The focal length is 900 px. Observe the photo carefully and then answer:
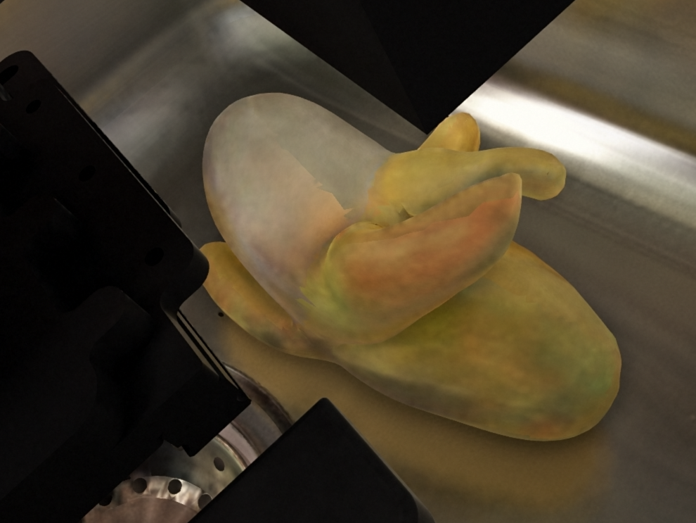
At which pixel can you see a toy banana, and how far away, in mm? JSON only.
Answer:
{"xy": [381, 287], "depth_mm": 202}

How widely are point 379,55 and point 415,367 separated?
153 millimetres

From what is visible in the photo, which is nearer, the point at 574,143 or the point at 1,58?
the point at 1,58

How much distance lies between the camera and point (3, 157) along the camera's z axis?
118 mm

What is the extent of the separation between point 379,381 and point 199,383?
13.9cm

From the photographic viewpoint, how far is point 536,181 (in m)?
0.22

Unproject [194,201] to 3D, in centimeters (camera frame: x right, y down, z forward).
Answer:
(-5.2, -2.0, 30.6)

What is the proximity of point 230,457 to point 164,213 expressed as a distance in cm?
17.0

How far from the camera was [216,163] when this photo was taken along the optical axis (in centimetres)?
23.7

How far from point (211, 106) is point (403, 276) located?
0.16m

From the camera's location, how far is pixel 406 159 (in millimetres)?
232

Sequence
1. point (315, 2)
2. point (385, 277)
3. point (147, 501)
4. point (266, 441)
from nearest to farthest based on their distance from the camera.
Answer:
point (315, 2), point (385, 277), point (266, 441), point (147, 501)

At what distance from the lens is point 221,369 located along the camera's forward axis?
97mm

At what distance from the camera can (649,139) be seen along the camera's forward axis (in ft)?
0.94

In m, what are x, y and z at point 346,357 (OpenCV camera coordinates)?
(0.000, 0.025, 0.232)

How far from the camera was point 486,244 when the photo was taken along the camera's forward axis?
190 millimetres

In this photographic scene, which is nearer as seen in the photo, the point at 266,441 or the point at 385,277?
the point at 385,277

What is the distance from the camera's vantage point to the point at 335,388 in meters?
0.26
